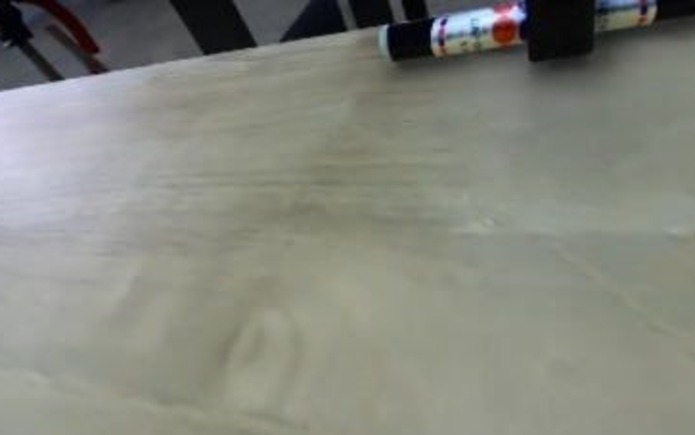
The spot at x=127, y=71 is less than 40 centimetres from camera, true? (Y/N)
Answer:
Y
Distance from camera: which is greater, the spot at x=412, y=424 or the spot at x=228, y=365?
Answer:
The spot at x=228, y=365
Distance, the spot at x=314, y=50 to the spot at x=412, y=424? [cm] Don't use digits.
Answer:
Nineteen centimetres
